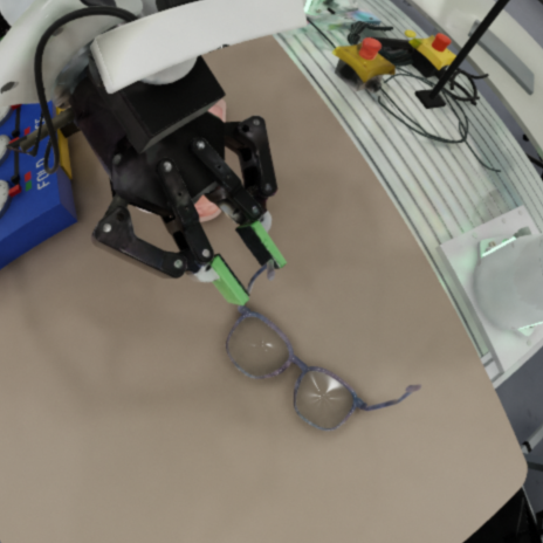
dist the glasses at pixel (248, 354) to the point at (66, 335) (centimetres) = 18.5
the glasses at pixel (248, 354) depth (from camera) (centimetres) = 29.5
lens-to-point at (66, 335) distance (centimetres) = 29.2
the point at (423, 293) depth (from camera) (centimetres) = 33.0
